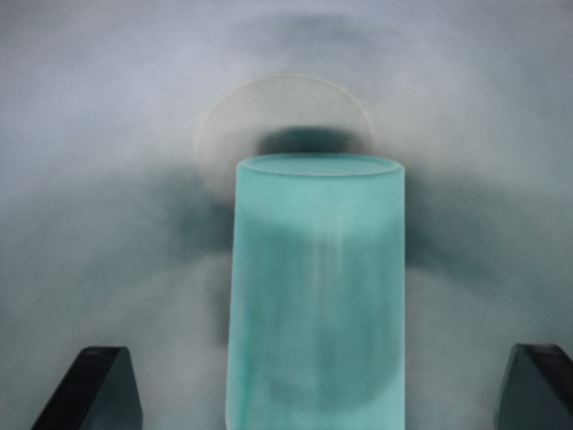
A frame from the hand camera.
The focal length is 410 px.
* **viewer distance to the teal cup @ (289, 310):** 8.3 cm
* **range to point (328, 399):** 8.6 cm
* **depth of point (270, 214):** 8.1 cm
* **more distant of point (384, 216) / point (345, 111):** point (345, 111)
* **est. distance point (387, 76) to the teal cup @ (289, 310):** 5.7 cm
